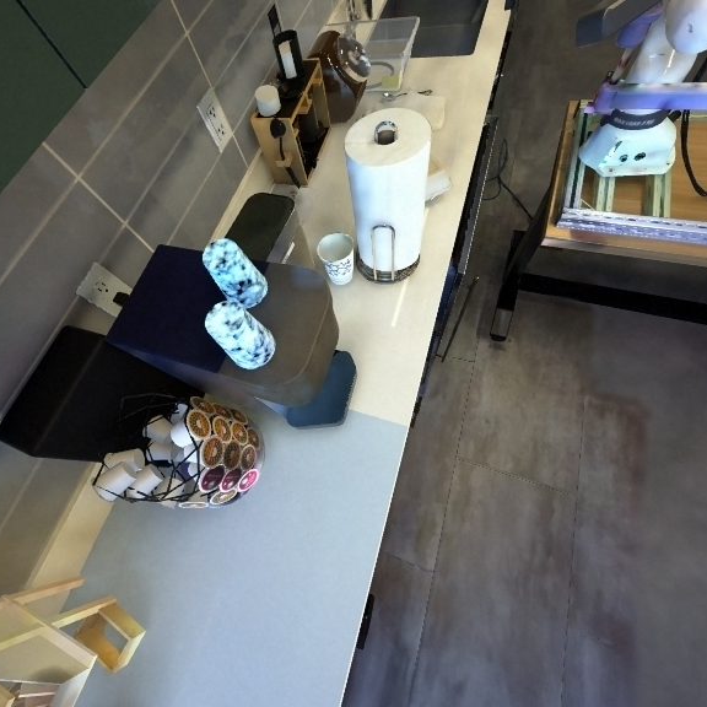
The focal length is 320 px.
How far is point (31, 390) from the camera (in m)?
0.495
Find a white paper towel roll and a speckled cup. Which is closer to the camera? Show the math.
White paper towel roll: at (392, 200), depth ≈ 58.4 cm
Speckled cup: at (247, 292), depth ≈ 44.2 cm
Comparison: 44.2 < 58.4
Closer: speckled cup
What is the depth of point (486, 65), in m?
1.049
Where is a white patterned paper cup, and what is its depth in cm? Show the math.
Position in the image: (340, 253)
Edges: (335, 233), (335, 283)
Size in pixels = 283 - 233 = 50 px
Physical size ≈ 12.1 cm
Depth = focal length × physical size / size in pixels = 320 × 12.1 / 50 = 77.4 cm
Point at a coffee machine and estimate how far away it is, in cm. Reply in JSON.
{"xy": [197, 359], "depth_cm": 45.0}
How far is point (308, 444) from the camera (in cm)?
69.9
